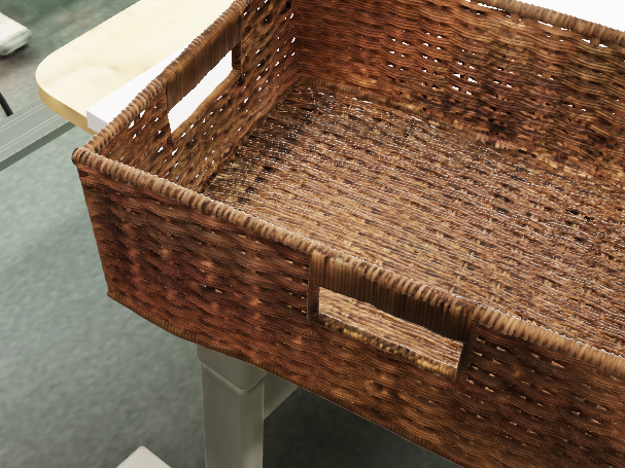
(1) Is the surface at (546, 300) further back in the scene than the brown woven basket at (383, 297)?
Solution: yes
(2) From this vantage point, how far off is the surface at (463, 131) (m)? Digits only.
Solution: 0.786
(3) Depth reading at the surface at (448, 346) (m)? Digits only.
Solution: 0.647
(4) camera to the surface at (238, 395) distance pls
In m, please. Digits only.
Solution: 0.977
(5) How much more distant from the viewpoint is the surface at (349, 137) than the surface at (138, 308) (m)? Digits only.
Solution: 0.119
